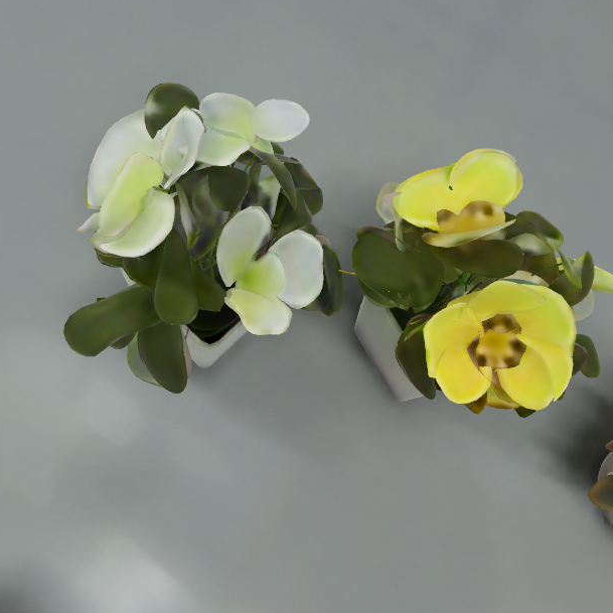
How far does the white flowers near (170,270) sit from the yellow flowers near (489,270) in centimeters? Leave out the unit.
12.2
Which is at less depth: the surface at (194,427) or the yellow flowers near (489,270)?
yellow flowers near (489,270)
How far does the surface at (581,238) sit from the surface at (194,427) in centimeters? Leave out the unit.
29.3
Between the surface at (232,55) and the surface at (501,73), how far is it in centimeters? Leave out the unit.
20.6
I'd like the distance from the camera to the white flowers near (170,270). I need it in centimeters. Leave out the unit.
24.6
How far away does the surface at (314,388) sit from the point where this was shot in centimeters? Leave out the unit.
37.2
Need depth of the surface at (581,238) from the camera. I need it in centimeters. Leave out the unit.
44.6
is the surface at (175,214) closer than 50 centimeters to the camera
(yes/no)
Yes
